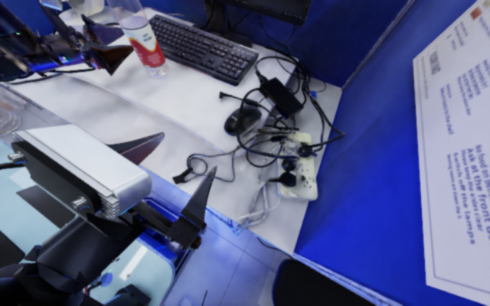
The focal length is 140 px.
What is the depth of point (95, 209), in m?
0.074
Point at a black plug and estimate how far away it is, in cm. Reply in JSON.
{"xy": [310, 152], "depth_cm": 36.2}
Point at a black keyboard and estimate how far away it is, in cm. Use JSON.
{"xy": [228, 65], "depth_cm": 44.1}
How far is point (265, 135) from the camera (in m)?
0.435
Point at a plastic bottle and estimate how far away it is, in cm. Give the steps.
Pixel: (145, 42)
Edge pixels: (129, 41), (151, 28)
Apparent size = √((151 - 129)² + (41 - 28)²) = 26 px
Real size ≈ 6.2 cm
Depth = focal length · real size / apparent size = 140 · 6.2 / 26 = 33.4 cm
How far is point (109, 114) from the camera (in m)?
0.439
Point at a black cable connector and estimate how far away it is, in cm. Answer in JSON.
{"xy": [178, 180], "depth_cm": 34.9}
